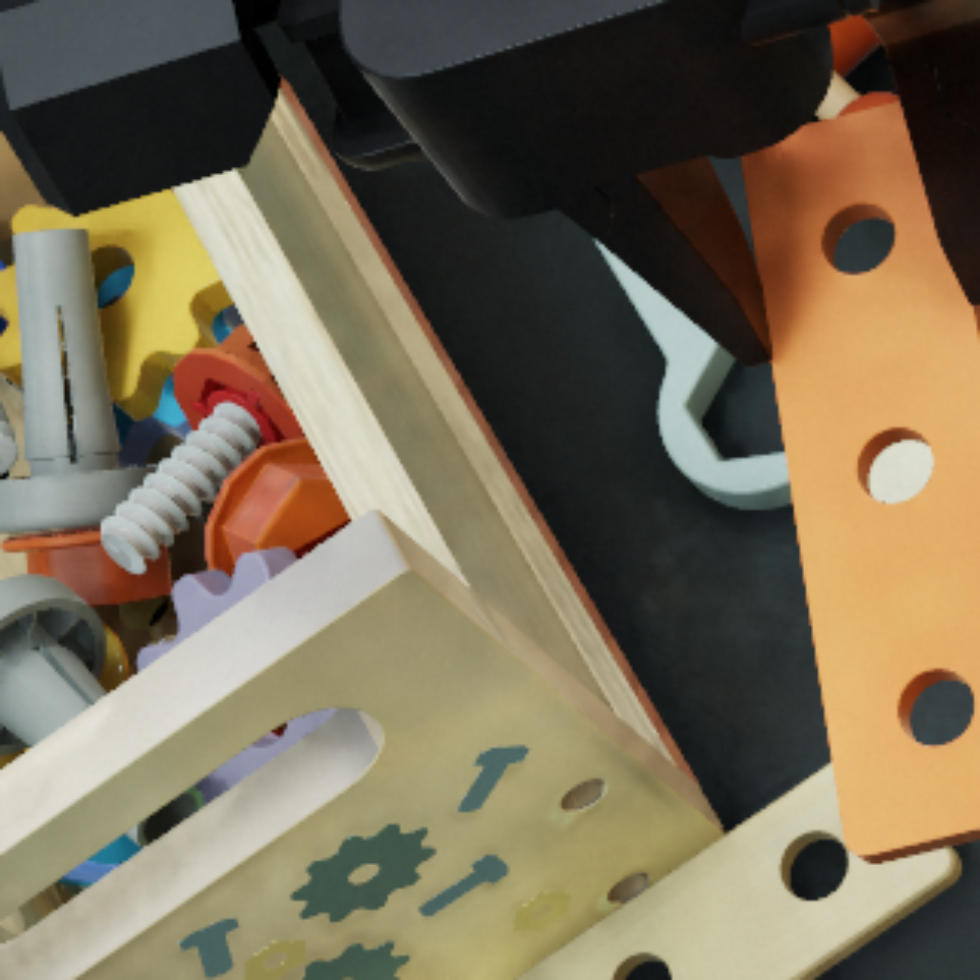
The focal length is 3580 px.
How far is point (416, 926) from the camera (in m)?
0.588
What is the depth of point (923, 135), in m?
0.481
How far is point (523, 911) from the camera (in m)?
0.600
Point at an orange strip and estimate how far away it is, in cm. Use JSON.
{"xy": [877, 578], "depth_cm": 50.1}
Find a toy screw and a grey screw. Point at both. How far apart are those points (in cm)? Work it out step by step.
Toy screw: pixel (10, 703), depth ≈ 62.2 cm
Grey screw: pixel (32, 505), depth ≈ 64.6 cm
Offset in the image plane ≈ 3.4 cm
Depth offset = 64.6 - 62.2 = 2.4 cm
Total distance = √(offset in the image plane² + depth offset²) = √(3.4² + 2.4²) = 4.2 cm
